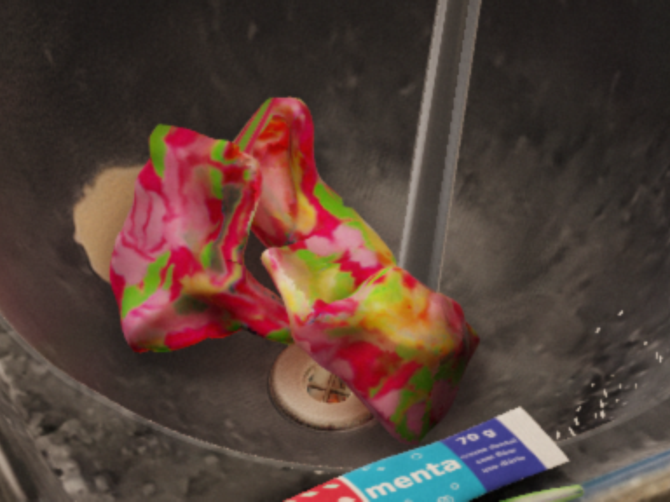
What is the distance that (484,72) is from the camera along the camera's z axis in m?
1.774

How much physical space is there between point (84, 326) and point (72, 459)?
0.877 feet

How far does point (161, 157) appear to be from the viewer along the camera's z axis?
1.700 metres

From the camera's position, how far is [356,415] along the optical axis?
171.1 centimetres

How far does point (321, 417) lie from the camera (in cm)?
170.9

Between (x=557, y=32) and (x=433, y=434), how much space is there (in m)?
0.233

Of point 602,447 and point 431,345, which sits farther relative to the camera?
point 431,345

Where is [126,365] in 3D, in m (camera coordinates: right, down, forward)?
(-0.110, 0.060, 1.690)

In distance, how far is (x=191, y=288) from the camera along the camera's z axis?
1.684m

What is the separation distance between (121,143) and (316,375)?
0.165m

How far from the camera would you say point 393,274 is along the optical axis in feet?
5.484

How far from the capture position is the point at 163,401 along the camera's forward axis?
168.6 centimetres

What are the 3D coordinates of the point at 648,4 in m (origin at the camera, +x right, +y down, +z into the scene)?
(0.166, -0.131, 1.702)

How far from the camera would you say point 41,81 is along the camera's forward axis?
1.701m

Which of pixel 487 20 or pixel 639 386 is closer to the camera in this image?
pixel 639 386

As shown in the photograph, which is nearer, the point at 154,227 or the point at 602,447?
the point at 602,447

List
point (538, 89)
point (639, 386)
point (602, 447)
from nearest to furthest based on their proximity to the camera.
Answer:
1. point (602, 447)
2. point (639, 386)
3. point (538, 89)

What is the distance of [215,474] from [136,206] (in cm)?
32.4

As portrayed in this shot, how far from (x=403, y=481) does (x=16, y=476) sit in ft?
0.551

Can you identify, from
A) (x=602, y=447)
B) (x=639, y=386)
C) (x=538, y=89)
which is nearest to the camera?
(x=602, y=447)

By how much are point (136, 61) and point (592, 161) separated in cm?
25.3

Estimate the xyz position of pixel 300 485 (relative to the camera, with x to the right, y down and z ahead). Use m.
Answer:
(-0.015, 0.103, 1.416)

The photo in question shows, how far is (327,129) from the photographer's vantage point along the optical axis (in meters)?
1.787
